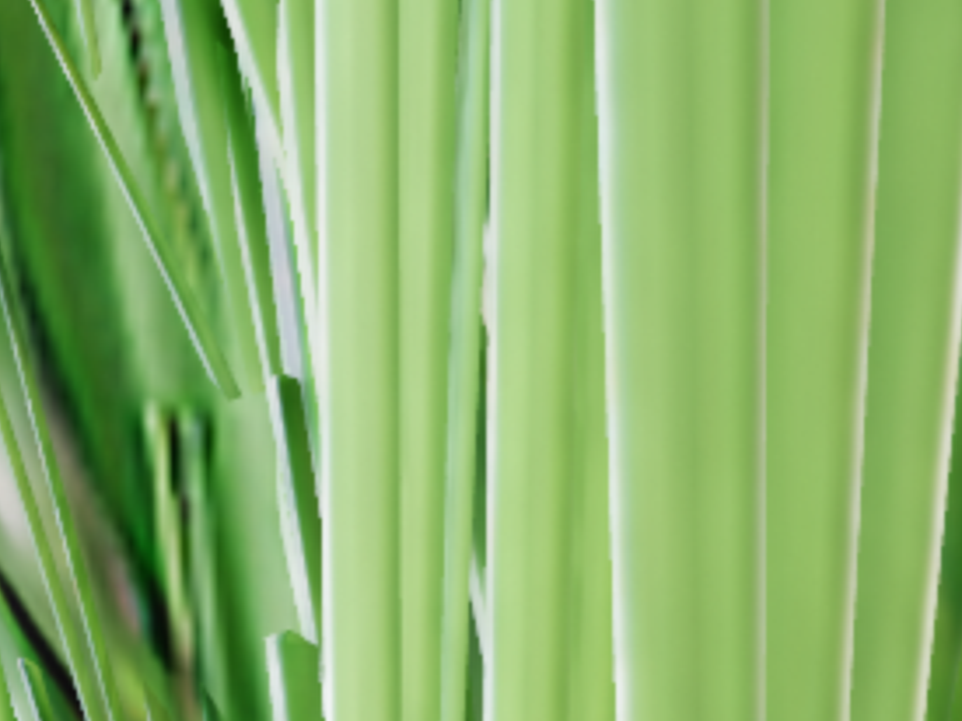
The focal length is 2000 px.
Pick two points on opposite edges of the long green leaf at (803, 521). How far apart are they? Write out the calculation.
Real size ≈ 1.3 cm
Edge pixels: (613, 521), (943, 521)
Size in pixels = 943 − 613 = 330 px
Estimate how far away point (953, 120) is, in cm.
7.1
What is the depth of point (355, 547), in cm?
12.5
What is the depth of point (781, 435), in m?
0.074
